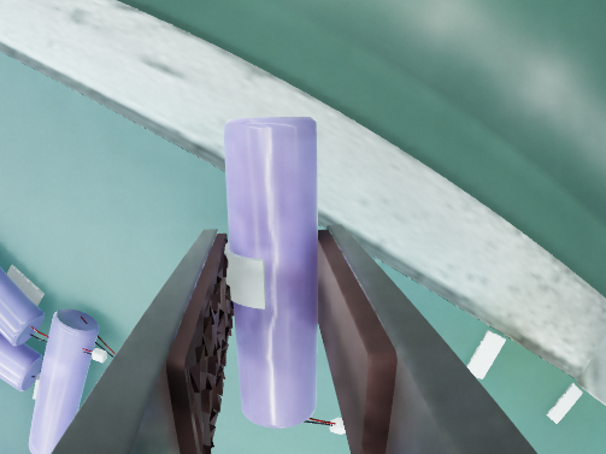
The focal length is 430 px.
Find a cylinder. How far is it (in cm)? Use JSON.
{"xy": [288, 277], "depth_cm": 8.2}
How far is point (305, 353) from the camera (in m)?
0.09
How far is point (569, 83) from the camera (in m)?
0.17
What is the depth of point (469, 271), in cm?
15.0
